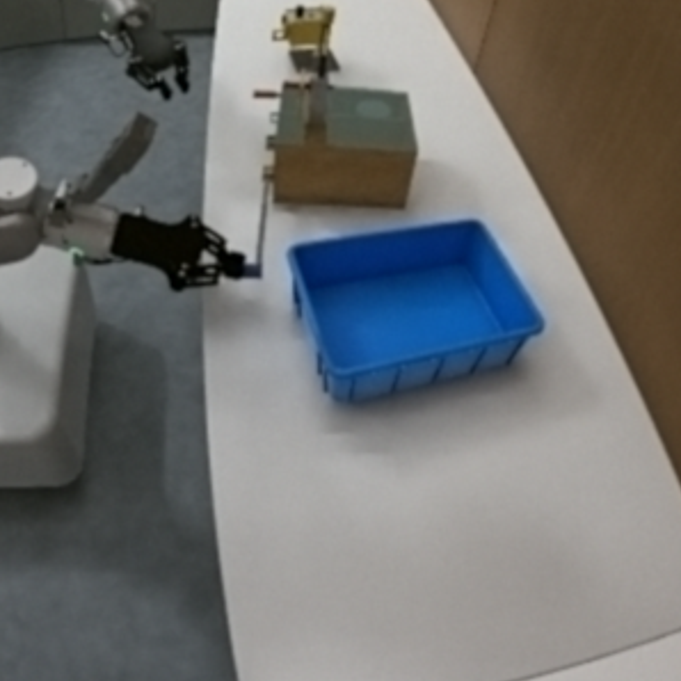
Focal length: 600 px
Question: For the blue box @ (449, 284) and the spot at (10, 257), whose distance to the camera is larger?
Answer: blue box @ (449, 284)

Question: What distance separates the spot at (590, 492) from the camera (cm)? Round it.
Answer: 56

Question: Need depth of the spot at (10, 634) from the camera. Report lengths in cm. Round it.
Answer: 94

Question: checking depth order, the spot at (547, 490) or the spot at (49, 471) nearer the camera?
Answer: spot at (547, 490)

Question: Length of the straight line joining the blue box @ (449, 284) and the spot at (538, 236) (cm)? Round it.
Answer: 18

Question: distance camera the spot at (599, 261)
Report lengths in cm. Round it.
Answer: 71

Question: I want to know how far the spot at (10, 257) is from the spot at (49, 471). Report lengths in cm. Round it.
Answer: 63

